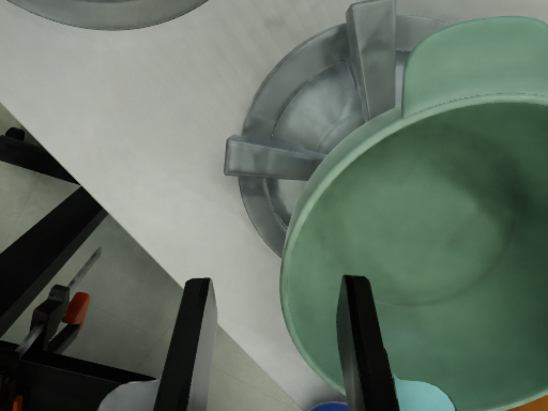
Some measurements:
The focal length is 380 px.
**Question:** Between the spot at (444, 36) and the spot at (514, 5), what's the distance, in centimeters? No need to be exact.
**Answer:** That's roughly 10 cm.

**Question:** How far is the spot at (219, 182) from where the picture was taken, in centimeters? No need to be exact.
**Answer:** Its depth is about 19 cm.

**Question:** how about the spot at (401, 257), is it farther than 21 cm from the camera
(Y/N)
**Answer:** N

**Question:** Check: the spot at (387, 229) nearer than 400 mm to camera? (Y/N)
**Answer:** Y

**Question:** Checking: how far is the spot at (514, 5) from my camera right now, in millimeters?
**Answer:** It's about 161 mm away.

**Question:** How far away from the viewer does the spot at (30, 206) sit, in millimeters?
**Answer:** Somewhere near 1164 mm.

